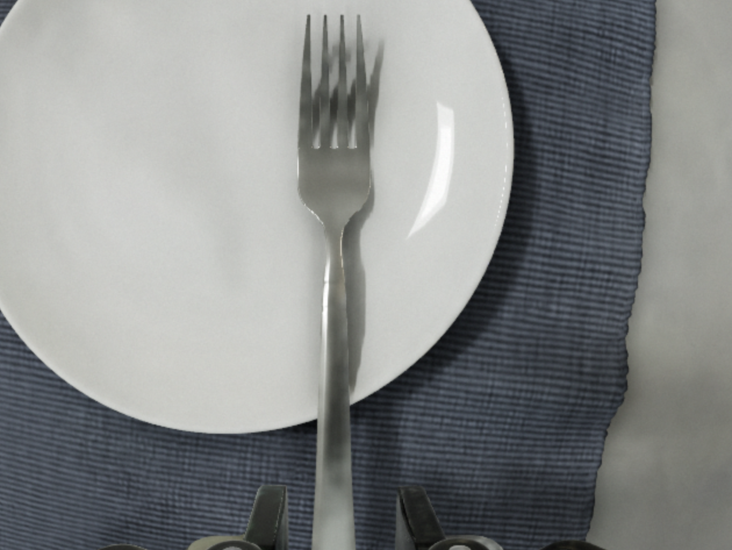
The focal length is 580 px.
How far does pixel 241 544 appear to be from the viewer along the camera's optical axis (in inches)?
3.90

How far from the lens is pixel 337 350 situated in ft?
0.603

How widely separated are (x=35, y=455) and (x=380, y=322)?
0.502ft

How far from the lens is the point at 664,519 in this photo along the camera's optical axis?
0.228 m

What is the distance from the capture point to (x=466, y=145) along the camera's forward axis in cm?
19.3

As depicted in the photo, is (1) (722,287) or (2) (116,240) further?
(1) (722,287)

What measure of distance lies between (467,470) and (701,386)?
4.39 inches

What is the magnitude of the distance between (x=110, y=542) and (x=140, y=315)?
102mm

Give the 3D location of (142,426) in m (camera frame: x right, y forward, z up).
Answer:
(-0.086, 0.209, -0.059)

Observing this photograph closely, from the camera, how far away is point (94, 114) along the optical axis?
194 millimetres

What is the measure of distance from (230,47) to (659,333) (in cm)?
20.3

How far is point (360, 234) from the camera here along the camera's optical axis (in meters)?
0.201

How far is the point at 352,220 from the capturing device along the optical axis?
0.659 feet

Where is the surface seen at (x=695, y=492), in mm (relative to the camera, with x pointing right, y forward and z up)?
(153, 228, -100)

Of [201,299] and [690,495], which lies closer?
[201,299]

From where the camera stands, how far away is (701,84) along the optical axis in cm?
21.8
